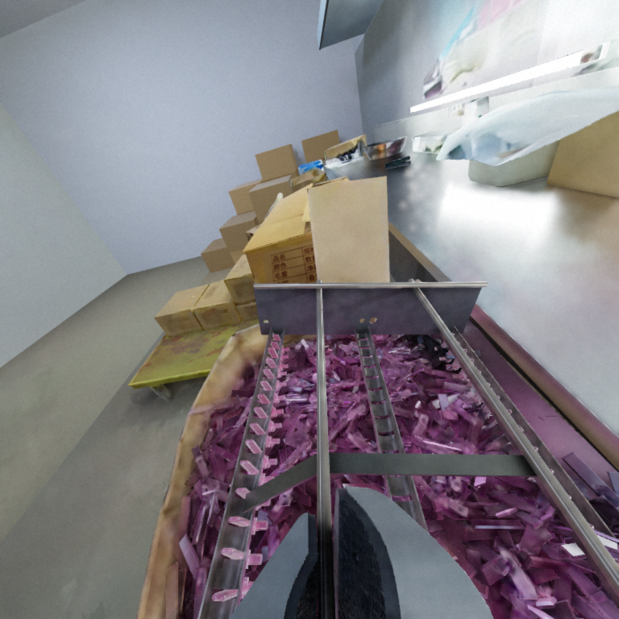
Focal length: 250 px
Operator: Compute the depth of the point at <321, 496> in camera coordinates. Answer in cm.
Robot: 9.0cm.
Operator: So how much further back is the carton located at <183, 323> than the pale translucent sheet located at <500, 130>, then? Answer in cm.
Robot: 129.3cm.
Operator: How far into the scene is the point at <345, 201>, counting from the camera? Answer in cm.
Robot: 34.5cm.
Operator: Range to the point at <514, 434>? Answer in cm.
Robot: 10.8cm.
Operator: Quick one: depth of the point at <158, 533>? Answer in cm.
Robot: 18.0cm.
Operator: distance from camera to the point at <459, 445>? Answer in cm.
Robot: 17.0cm.
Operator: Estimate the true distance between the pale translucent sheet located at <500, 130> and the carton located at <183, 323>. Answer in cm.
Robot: 185.0cm.
